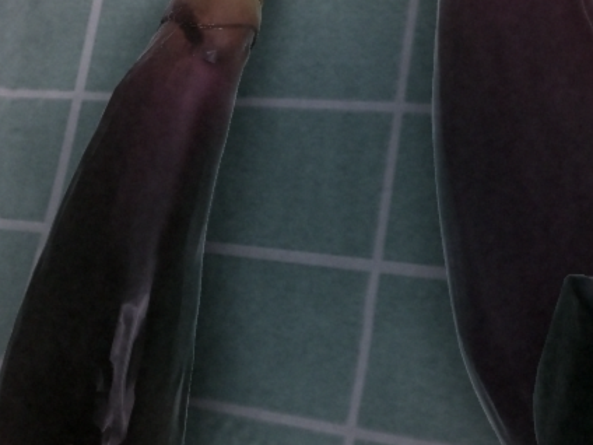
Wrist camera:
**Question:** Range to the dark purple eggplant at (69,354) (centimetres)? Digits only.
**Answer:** 17.3

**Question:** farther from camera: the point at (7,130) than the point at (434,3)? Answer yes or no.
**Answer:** Yes

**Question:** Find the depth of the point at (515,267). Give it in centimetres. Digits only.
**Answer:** 14.6

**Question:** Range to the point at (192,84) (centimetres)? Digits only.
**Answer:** 19.3

